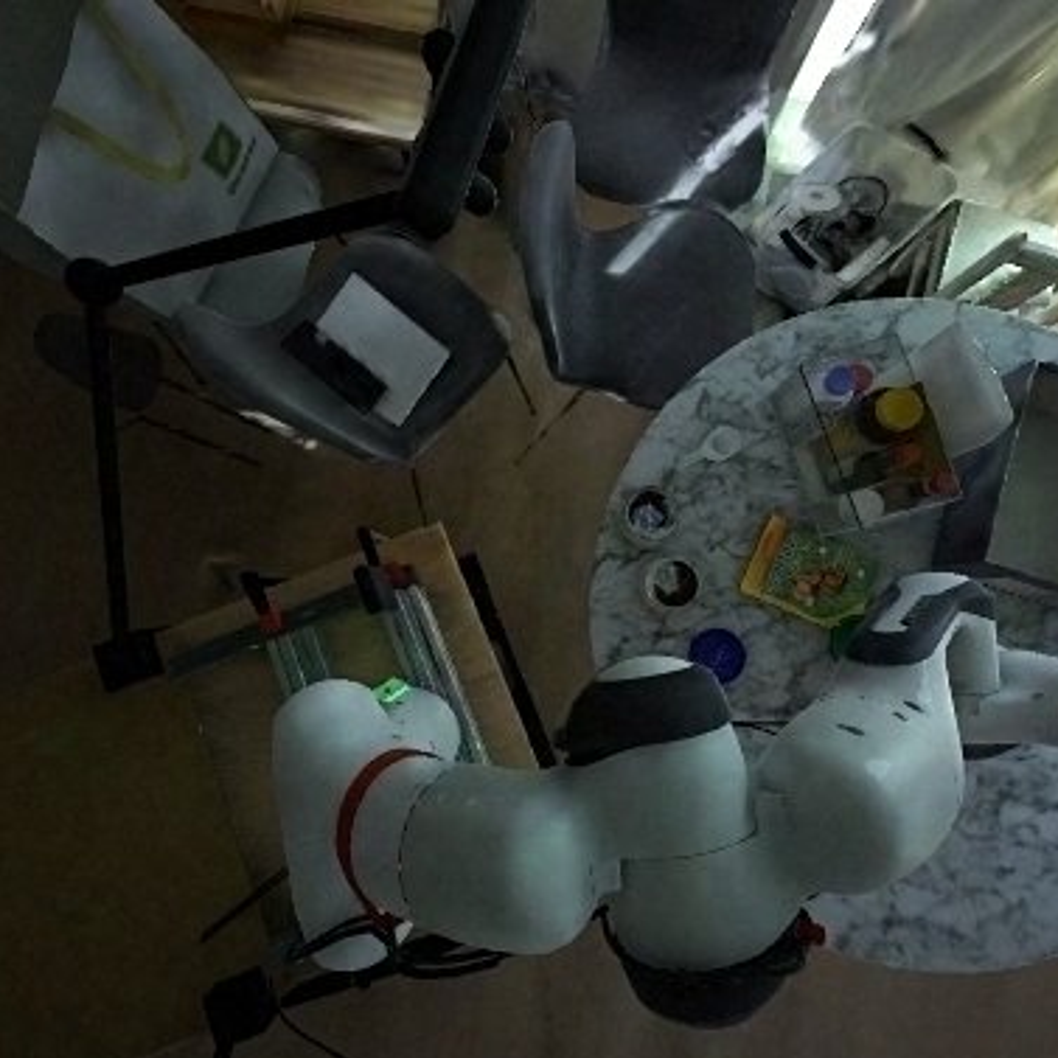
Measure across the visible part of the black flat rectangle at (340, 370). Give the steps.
True size: about 24.8 cm
Edges: (292, 331), (379, 403)
Size in pixels = sqrt((379 - 292)^2 + (403 - 331)^2) = 113 px
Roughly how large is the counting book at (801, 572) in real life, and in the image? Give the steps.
True size: about 18.8 cm
Edges: (755, 552), (866, 600)
Size in pixels = sqrt((866 - 755)^2 + (600 - 552)^2) = 121 px
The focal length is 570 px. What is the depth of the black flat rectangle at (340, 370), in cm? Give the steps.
Distance = focal length * true size / size in pixels = 570 * 24.8 / 113 = 125.1 cm
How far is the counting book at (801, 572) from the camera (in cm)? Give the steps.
Distance = focal length * true size / size in pixels = 570 * 18.8 / 121 = 88.6 cm
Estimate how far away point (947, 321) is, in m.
0.93
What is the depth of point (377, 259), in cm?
127.0
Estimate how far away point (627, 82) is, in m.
1.30
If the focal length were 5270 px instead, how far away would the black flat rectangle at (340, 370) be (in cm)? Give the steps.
Distance = focal length * true size / size in pixels = 5270 * 24.8 / 113 = 1156.6 cm
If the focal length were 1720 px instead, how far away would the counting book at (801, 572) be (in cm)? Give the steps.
Distance = focal length * true size / size in pixels = 1720 * 18.8 / 121 = 267.2 cm
